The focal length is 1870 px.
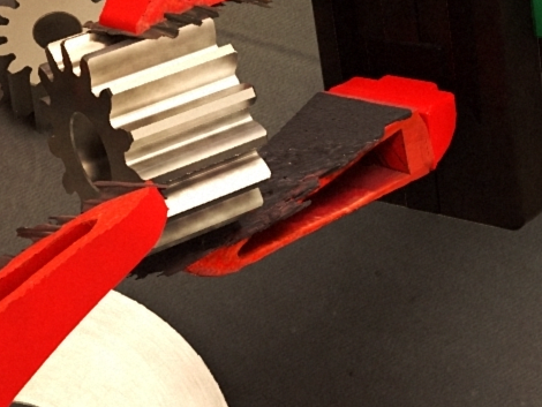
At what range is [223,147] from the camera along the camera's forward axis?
13.00 inches

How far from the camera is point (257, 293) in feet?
1.880

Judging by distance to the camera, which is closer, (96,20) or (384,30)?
(384,30)

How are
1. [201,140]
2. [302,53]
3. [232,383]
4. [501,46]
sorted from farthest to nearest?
[302,53]
[232,383]
[501,46]
[201,140]

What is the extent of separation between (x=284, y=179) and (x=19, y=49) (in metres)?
0.236

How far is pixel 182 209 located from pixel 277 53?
0.962 ft

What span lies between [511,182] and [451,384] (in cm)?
17.1

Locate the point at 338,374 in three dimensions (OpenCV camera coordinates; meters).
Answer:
(0.020, 0.051, 0.560)

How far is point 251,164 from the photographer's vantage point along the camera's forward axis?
13.32 inches

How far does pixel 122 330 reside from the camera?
1.825 ft

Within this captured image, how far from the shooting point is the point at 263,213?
359 millimetres

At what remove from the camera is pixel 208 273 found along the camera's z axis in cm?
35.3

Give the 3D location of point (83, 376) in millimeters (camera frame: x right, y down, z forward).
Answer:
(-55, 50, 548)

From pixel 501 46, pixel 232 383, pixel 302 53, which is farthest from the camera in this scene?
pixel 302 53

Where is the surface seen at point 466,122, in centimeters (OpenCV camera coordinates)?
(4.2, -1.7, 39.9)

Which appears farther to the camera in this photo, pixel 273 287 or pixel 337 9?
pixel 273 287

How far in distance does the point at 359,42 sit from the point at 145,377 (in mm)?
174

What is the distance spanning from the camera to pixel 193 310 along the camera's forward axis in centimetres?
56.9

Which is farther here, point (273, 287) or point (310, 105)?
point (273, 287)

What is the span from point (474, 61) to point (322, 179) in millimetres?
46

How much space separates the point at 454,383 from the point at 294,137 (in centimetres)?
19.7

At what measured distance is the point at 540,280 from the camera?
57.8 cm

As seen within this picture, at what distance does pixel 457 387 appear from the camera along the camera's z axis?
559mm
